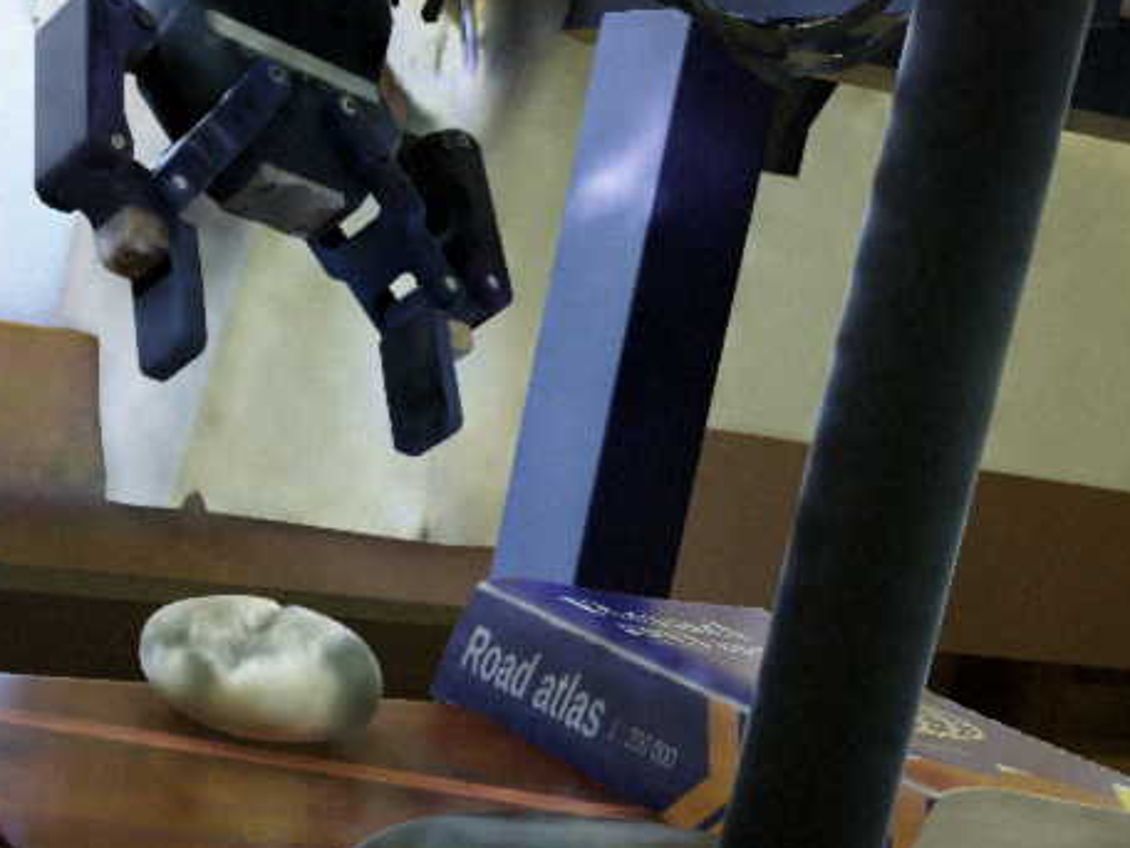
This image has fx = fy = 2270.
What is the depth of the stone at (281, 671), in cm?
55.6
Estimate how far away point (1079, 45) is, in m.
0.34
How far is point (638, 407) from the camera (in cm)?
103.9
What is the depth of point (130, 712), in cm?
55.2
